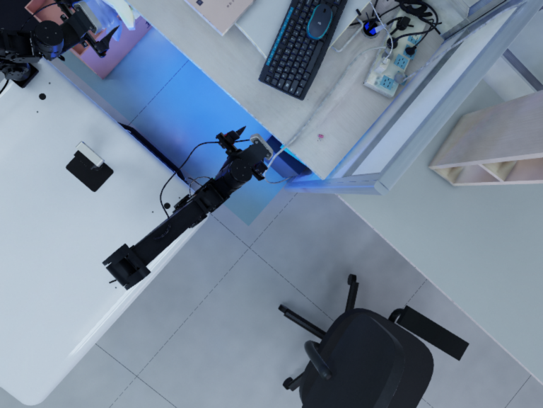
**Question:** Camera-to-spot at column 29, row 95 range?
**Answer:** 1.24 metres.

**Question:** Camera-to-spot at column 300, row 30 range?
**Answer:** 1.25 metres.

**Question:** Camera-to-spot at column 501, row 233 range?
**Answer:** 1.45 metres.

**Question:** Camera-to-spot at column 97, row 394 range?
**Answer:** 2.02 metres.

